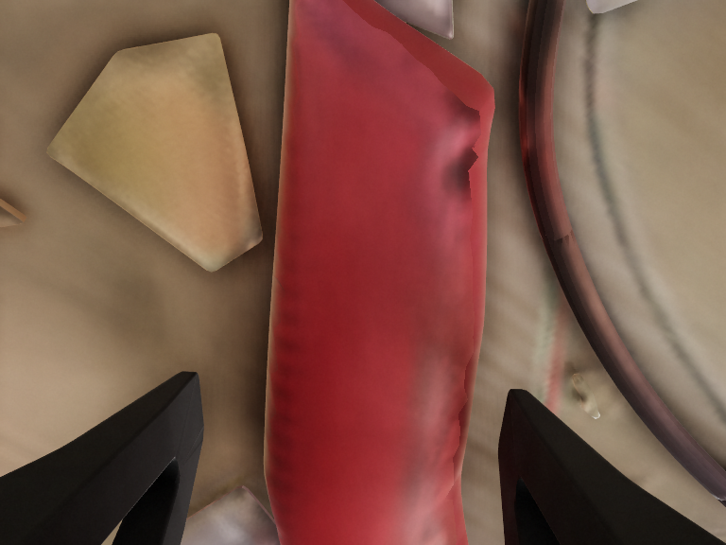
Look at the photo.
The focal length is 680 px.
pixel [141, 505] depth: 10.3 cm
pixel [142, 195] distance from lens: 10.3 cm
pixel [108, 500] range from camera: 7.9 cm
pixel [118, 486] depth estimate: 8.2 cm
